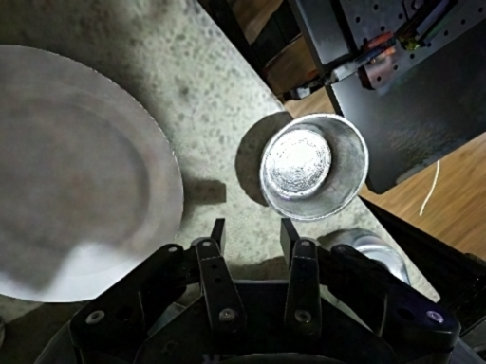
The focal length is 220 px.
Measured side to side, is the small silver metal bowl located at (302,176) larger than 0.2 metres? (Y/N)
N

what depth is the small silver metal bowl located at (302,176) at
Answer in m.
around 0.263 metres

